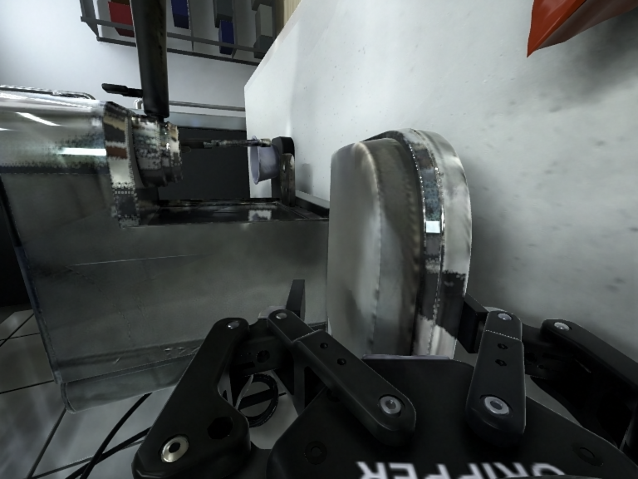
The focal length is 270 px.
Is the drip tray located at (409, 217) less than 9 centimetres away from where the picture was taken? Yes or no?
no
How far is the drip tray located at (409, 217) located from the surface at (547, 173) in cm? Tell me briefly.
8.0 centimetres
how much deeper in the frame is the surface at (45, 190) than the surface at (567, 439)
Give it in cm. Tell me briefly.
Around 13.9 centimetres, I think.
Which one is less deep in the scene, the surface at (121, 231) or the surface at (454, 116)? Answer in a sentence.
That would be the surface at (454, 116).
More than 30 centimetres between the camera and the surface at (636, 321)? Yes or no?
no
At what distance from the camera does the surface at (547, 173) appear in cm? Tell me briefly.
Depth: 13.6 centimetres.
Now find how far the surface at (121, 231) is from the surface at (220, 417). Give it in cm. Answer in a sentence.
I get 22.4 centimetres.
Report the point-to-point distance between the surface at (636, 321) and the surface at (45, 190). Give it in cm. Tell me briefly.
Just about 36.0 centimetres.
